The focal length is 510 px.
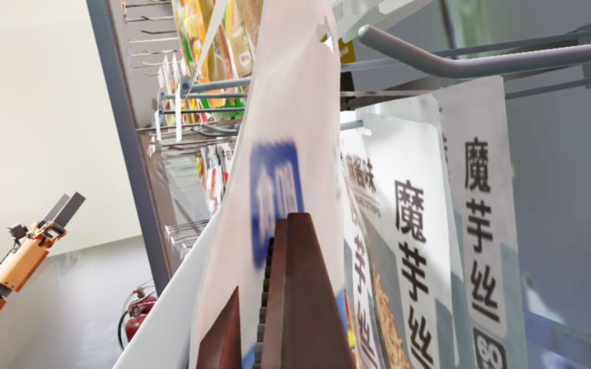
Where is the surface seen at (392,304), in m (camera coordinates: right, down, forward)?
(0.072, 0.089, 0.383)

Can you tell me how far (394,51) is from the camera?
0.453 feet

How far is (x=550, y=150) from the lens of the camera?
1.727 feet

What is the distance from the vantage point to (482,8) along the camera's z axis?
57.5cm

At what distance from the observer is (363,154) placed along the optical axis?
38.7 centimetres

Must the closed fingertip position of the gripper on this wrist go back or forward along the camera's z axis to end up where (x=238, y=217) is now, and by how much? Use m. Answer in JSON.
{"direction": "back", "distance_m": 0.030}

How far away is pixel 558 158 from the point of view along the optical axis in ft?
1.70

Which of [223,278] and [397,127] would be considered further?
[397,127]

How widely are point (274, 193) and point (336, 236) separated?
0.155 feet

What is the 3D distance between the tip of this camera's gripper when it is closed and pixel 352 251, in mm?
253

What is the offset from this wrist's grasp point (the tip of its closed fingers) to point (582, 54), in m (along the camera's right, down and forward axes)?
(0.093, -0.055, 0.057)

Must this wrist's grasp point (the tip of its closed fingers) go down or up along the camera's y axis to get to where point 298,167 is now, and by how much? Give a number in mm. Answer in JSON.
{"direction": "up", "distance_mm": 20}

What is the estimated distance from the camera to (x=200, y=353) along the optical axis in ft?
0.18

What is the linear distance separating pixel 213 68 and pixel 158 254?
40.8 centimetres

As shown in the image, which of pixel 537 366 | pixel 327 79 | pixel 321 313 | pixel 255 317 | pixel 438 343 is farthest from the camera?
pixel 537 366

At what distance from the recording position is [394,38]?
13.8 cm

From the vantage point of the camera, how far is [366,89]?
2.948 feet

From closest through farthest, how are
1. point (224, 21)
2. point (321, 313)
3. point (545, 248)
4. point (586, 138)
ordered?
point (321, 313) → point (586, 138) → point (545, 248) → point (224, 21)

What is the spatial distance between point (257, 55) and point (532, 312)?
0.65 meters

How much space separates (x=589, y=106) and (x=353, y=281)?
0.29 m

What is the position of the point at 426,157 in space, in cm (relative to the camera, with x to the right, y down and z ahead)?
(7.7, -1.6, 30.1)

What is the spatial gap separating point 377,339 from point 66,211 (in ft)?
2.48

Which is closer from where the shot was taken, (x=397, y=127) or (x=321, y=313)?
(x=321, y=313)

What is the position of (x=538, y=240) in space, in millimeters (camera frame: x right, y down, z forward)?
(271, 62, 573)

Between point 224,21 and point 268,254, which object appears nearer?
point 268,254

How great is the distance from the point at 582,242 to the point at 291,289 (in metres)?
0.53

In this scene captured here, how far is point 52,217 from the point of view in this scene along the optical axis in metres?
0.96
